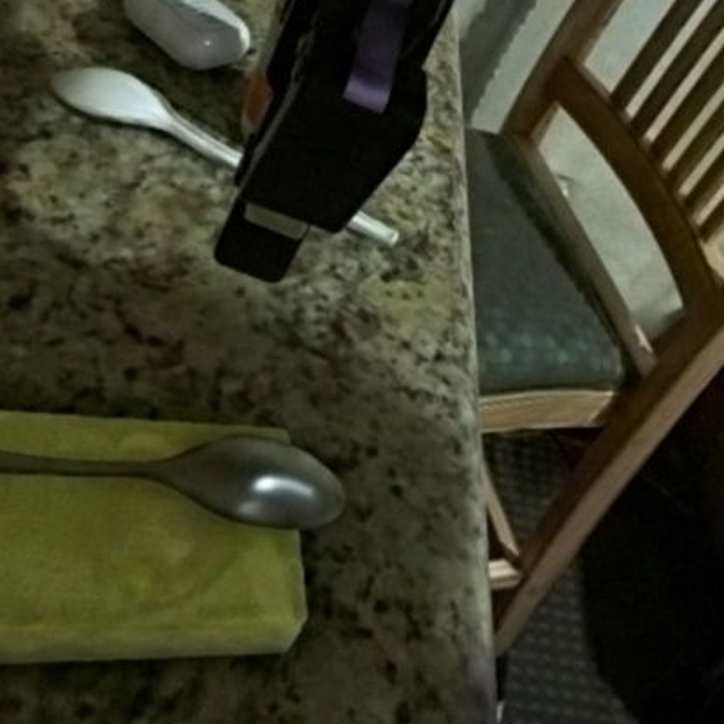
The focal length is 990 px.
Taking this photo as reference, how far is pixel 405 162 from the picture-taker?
1.632 ft

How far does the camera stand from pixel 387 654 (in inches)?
12.59

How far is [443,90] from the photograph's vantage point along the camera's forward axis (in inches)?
21.92

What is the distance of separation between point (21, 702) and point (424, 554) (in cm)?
13.1

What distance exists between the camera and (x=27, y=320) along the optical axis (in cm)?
36.2

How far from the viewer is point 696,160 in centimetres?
101.6

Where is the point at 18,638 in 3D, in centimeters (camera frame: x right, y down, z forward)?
(-8.7, 7.0, 27.6)

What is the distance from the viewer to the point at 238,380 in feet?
1.223

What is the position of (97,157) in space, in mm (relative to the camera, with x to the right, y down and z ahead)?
(-110, -88, 428)

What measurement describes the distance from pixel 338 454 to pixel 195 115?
0.638 feet

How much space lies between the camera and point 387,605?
13.03 inches

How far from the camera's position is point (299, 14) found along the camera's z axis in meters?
0.237

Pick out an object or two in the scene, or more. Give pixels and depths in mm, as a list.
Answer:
- wooden chair (542, 320): 981 mm
- silver metal spoon (287, 471): 312 mm
- white pill box (187, 27): 476 mm
- white spoon (115, 99): 438 mm
- yellow green sponge (30, 557): 284 mm
